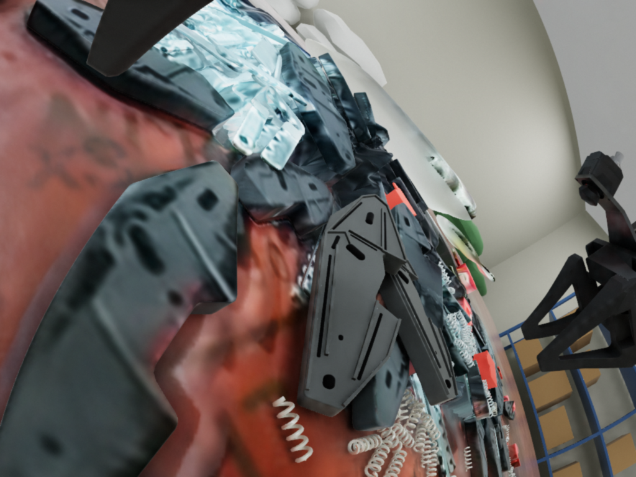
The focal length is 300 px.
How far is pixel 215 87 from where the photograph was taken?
0.487ft

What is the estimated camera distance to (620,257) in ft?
0.433

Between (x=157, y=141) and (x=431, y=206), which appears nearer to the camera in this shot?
(x=157, y=141)

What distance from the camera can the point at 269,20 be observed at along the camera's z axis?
0.285m

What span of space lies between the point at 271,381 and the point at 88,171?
0.085 m

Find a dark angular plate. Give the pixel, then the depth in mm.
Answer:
[70,428], 29 mm

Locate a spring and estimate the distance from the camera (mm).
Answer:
[288, 425], 75 mm

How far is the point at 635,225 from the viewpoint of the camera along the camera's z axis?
5.71 inches

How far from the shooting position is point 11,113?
1.81 inches

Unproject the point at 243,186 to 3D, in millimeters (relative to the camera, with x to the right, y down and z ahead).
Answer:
(-31, -22, 119)

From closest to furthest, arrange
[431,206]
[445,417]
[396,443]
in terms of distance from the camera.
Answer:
[396,443] → [445,417] → [431,206]

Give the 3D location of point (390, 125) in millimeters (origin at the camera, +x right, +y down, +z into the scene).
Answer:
(98, -152, 374)

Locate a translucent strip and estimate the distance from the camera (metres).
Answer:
[241, 141], 0.121 metres

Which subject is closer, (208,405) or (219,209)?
(208,405)

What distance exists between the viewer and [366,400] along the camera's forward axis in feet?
0.340

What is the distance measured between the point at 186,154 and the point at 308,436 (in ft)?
0.374

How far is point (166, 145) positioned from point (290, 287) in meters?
0.077

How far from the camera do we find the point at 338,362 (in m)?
0.094

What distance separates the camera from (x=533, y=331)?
0.191m

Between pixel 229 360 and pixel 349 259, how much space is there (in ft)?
0.242
